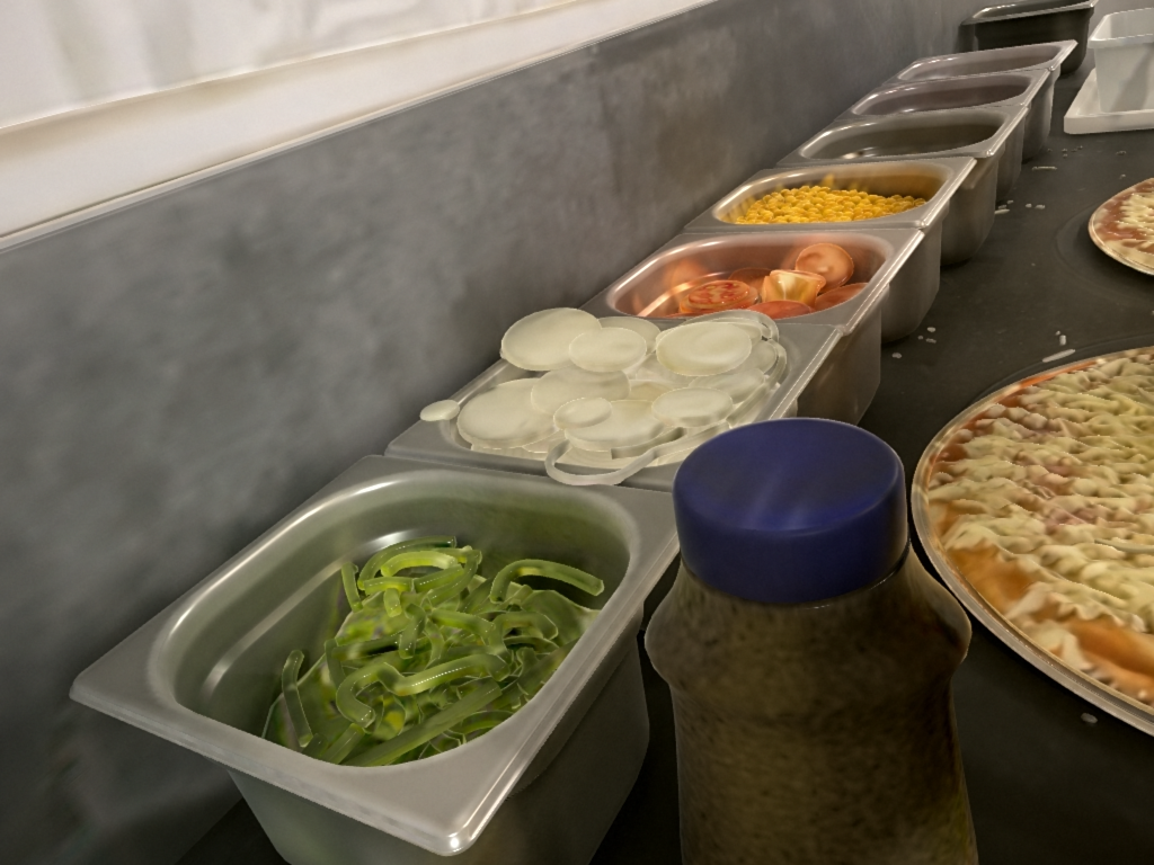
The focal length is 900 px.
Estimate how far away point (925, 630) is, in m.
0.223
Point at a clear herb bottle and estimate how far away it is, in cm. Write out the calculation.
Position in the image: (862, 764)
Opposite edges: (672, 702), (953, 692)
Size in the image = sqrt((953 - 672)**2 + (702 - 692)**2) = 281 px
True size ~ 7.4 cm
Depth = focal length * true size / size in the image = 900 * 7.4 / 281 = 23.7 cm
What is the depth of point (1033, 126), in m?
0.976
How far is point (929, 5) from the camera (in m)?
1.212
